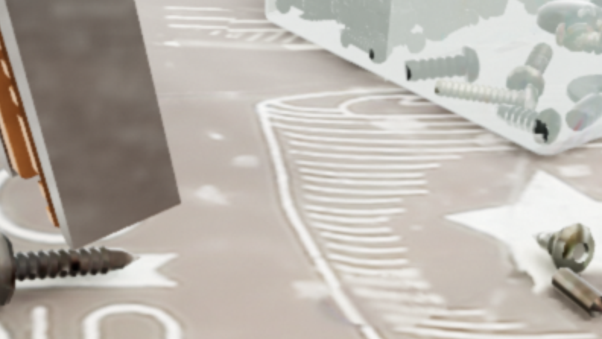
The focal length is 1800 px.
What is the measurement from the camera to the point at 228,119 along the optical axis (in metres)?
0.313

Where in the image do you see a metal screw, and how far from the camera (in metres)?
[569, 253], 0.267 metres

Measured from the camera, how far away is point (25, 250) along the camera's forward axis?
0.878 feet

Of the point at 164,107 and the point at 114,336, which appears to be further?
the point at 164,107

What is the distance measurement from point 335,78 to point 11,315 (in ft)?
0.328

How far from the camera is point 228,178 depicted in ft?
0.960

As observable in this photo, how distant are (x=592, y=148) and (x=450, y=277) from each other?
2.17 inches

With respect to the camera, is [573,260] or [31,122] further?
[573,260]

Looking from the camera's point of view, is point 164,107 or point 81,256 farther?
point 164,107

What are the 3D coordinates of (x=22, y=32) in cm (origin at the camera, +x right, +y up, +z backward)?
(-3.2, 1.6, -20.8)

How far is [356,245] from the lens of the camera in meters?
0.275

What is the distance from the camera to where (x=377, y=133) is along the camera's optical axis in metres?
0.312

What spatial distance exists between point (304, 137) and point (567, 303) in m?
0.064

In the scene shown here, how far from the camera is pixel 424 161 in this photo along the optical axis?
0.993 ft

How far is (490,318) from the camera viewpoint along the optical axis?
259mm

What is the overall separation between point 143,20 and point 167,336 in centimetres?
11.5

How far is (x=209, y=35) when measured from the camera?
1.134ft

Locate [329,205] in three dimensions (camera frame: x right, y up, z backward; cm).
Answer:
(0.4, -0.6, -28.6)
